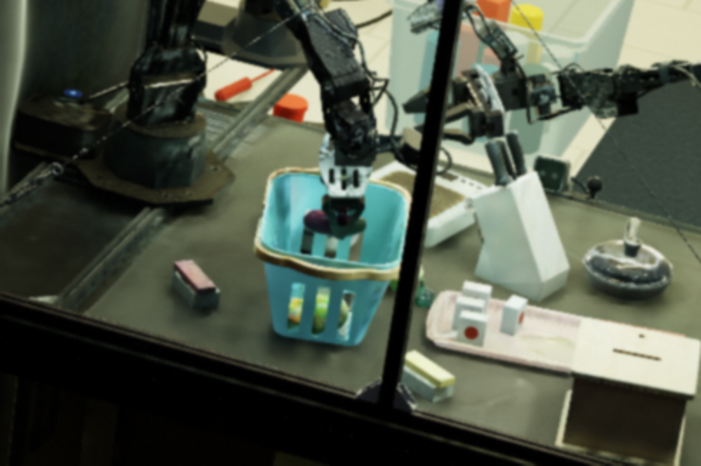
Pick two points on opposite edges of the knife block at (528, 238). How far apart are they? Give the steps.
Actual size ≈ 10.6 cm
Edges: (479, 255), (556, 229)
Size in the image = sqrt((556 - 479)^2 + (255 - 229)^2) = 81 px
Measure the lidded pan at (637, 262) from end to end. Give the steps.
Actual size ≈ 11.0 cm
Edges: (585, 261), (668, 261)
Size in the image = 668 - 585 = 83 px
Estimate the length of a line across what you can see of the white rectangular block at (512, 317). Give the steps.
Actual size ≈ 5.1 cm
Edges: (509, 335), (516, 296)
Size in the image = sqrt((516 - 509)^2 + (335 - 296)^2) = 40 px
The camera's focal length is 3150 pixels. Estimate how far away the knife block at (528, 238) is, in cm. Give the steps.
Distance = focal length * actual size / size in the image = 3150 * 10.6 / 81 = 412.2 cm
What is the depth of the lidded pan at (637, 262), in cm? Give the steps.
Distance = focal length * actual size / size in the image = 3150 * 11.0 / 83 = 417.5 cm
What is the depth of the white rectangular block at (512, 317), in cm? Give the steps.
Distance = focal length * actual size / size in the image = 3150 * 5.1 / 40 = 401.6 cm
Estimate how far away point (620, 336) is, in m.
3.77
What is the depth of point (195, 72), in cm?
418.0
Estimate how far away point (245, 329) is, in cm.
387.9
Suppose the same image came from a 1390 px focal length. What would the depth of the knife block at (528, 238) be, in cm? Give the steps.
Distance = focal length * actual size / size in the image = 1390 * 10.6 / 81 = 181.9 cm
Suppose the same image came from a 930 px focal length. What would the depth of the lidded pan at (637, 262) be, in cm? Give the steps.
Distance = focal length * actual size / size in the image = 930 * 11.0 / 83 = 123.3 cm
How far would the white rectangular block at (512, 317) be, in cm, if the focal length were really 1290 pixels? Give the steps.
Distance = focal length * actual size / size in the image = 1290 * 5.1 / 40 = 164.5 cm
